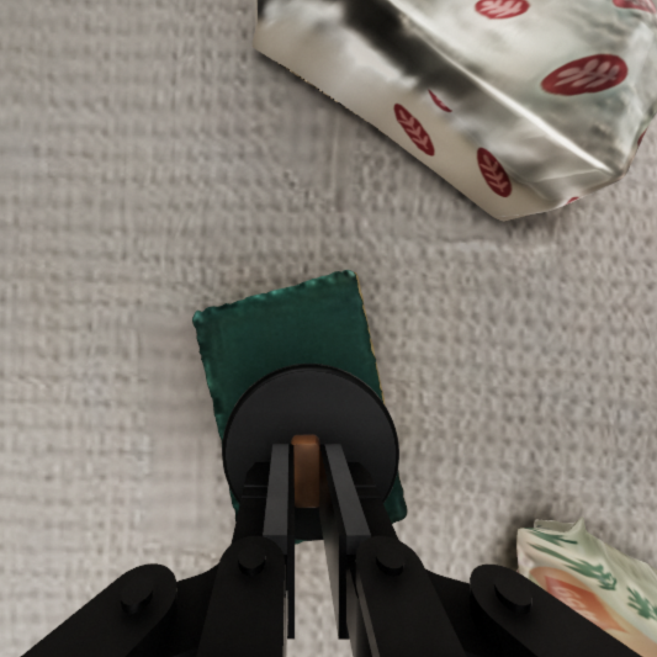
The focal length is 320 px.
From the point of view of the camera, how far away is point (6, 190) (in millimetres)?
113

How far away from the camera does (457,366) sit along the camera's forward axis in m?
0.159

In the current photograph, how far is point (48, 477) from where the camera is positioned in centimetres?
14.0

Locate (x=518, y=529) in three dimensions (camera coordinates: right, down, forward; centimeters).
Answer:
(7.8, 8.2, 17.1)

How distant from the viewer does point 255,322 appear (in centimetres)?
11.4

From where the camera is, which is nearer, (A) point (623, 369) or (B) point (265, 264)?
(B) point (265, 264)

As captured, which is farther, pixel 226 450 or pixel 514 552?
pixel 514 552

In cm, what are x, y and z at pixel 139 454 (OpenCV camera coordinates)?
(-8.9, 5.3, 14.4)

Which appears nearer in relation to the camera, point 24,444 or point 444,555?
point 24,444

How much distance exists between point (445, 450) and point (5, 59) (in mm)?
266

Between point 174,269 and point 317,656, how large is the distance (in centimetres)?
19.0

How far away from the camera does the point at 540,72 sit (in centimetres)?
10.2

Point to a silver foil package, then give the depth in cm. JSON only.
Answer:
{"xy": [488, 84], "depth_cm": 10.3}

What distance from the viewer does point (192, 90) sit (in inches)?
4.62

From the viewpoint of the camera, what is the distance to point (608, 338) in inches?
6.59

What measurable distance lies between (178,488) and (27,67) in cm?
20.2

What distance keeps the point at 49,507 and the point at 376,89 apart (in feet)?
0.754

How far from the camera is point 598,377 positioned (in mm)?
170
